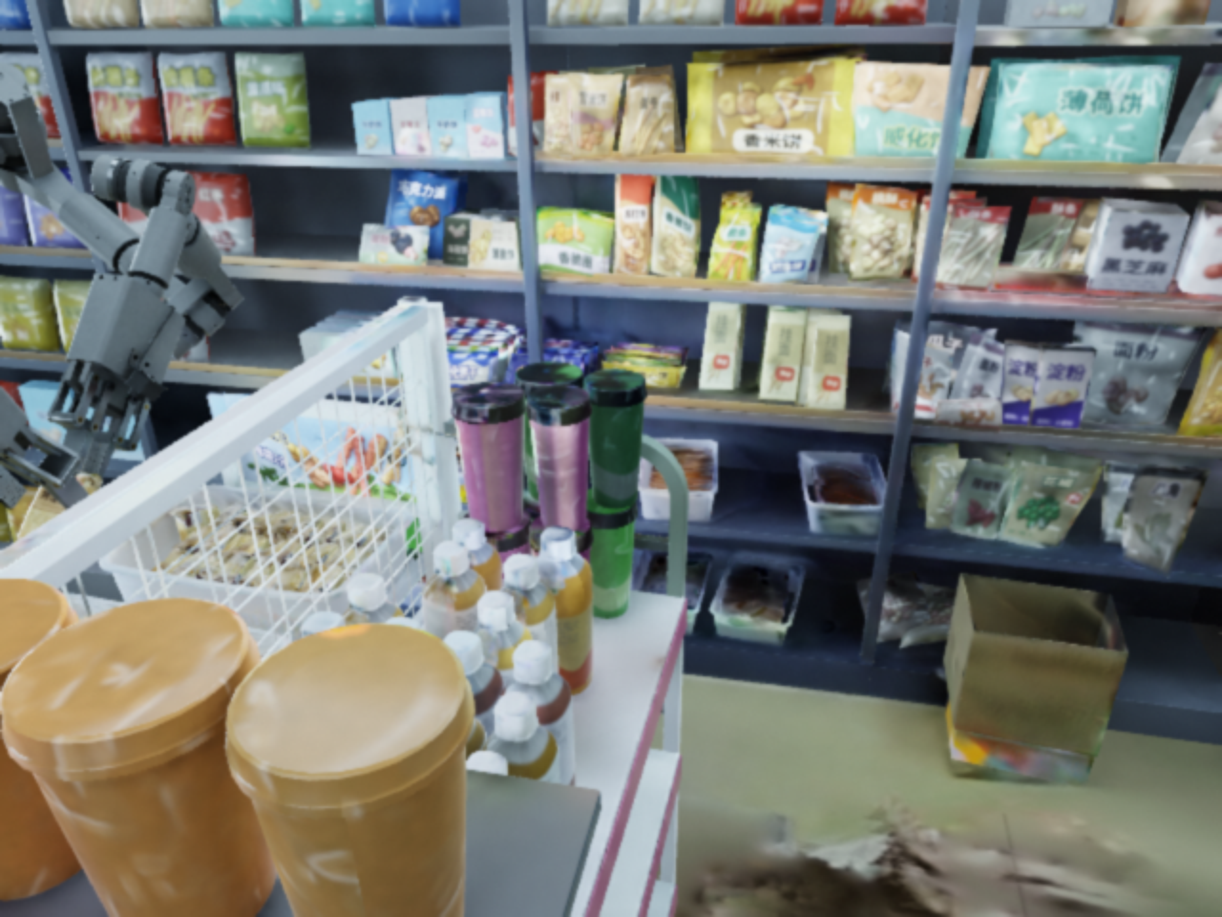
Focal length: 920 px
**Question:** Width of the cardboard box @ <1066, 661> greater than 0.53m?
A: No B: Yes
**Answer:** A

